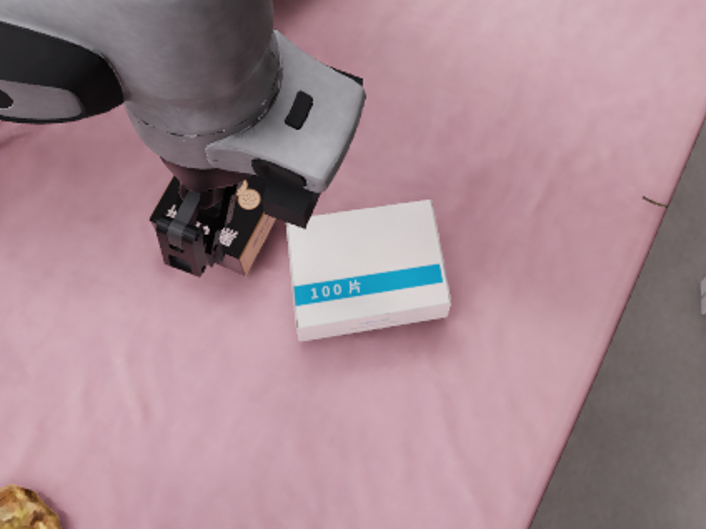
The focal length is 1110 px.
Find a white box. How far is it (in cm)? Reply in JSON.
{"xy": [407, 275], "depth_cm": 91.6}
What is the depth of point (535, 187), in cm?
99.6
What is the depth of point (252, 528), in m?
0.897
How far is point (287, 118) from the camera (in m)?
0.595
